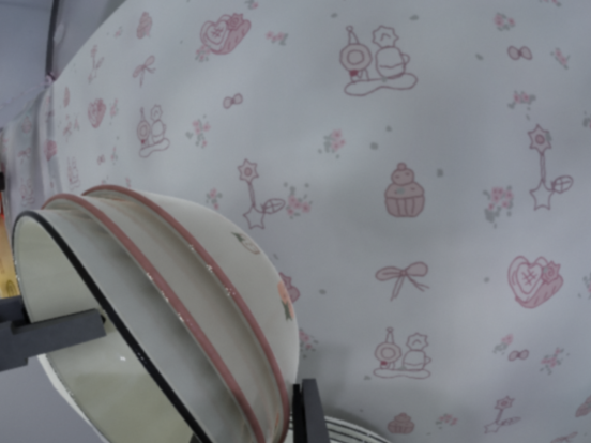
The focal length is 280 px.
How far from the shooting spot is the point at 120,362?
0.371ft

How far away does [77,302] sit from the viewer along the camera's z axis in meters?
0.10

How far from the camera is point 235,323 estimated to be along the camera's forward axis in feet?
0.19

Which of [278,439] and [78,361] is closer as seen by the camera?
[278,439]

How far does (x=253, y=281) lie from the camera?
7.1 cm

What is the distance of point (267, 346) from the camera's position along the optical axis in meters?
0.06

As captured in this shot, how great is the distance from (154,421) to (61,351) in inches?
2.30

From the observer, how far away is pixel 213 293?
0.06m

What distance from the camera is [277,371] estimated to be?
0.06 m

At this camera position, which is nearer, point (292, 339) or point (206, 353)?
point (206, 353)

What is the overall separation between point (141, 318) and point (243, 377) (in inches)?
0.96

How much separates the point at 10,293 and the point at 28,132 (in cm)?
30.8

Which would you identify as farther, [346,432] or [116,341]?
[346,432]

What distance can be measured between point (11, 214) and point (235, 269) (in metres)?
0.52

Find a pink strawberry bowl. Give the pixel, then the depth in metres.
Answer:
[243, 280], 0.067 metres

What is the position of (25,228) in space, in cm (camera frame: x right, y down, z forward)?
(-8.7, 0.1, 6.0)

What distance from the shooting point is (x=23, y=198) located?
0.31 metres

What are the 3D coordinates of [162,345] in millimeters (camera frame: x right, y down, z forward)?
(-23, 22, 42)
